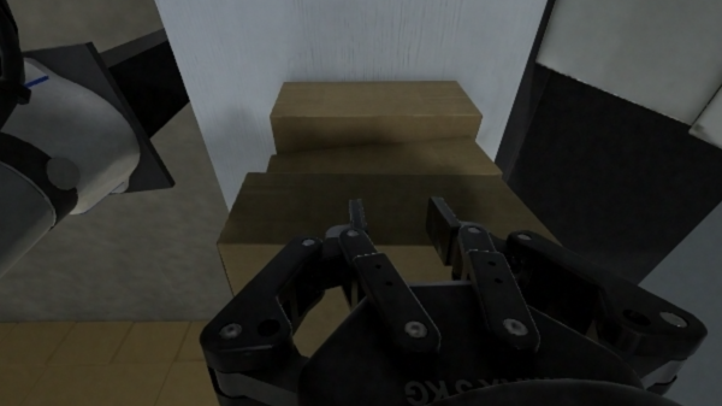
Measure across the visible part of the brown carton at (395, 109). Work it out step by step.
True size ≈ 21.8 cm
Endpoints: (269, 119), (473, 104)
Apparent size = √((473 - 269)² + (119 - 104)²) = 205 px
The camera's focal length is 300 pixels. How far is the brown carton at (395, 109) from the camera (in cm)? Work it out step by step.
Depth = focal length × true size / apparent size = 300 × 21.8 / 205 = 31.9 cm
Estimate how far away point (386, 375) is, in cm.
7.1
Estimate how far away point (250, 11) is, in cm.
33.8
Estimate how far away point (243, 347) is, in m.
0.076
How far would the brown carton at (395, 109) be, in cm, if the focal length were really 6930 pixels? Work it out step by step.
Depth = focal length × true size / apparent size = 6930 × 21.8 / 205 = 736.9 cm
